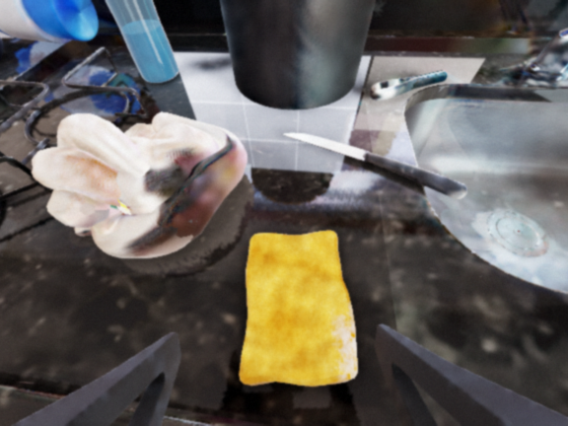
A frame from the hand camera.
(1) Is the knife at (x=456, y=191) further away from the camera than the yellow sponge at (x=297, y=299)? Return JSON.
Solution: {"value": true}
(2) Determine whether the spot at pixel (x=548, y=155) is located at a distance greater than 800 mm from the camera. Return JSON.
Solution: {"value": false}
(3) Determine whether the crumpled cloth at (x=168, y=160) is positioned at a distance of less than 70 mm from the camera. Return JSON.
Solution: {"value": false}
